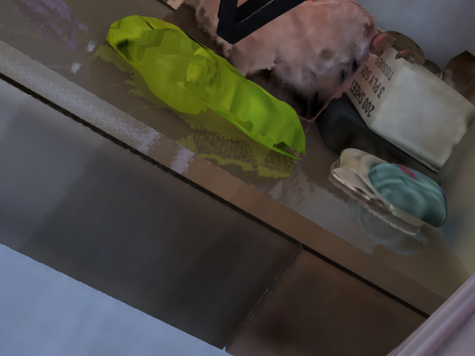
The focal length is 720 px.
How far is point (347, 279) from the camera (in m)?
0.527
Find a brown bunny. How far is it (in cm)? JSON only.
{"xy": [397, 41], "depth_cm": 77.3}
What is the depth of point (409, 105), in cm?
73.4
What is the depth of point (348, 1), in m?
0.759
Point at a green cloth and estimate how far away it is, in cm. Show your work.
Position in the image: (268, 119)
Opposite edges: (112, 24), (300, 153)
Size in pixels = sqrt((300 - 112)**2 + (153 - 24)**2) = 228 px
True size ~ 17.5 cm
Depth = focal length * true size / size in pixels = 720 * 17.5 / 228 = 55.3 cm
